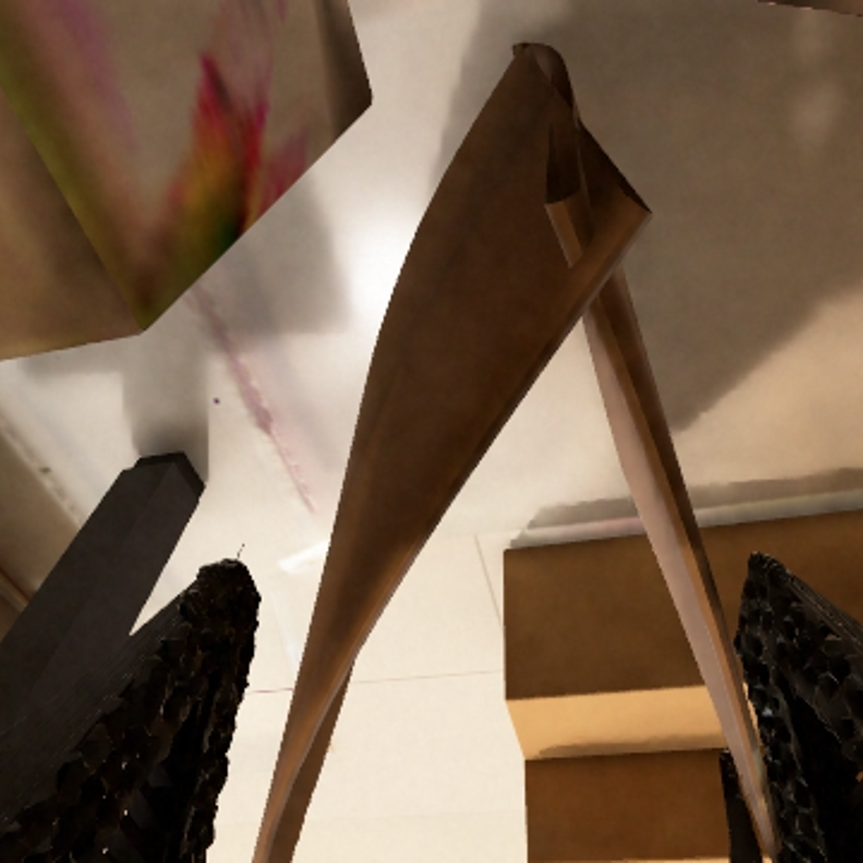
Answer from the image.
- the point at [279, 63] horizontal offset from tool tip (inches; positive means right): -1.6
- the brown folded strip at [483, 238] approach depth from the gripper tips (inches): 1.7
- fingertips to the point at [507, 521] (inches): 15.9
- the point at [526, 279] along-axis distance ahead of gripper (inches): 0.3
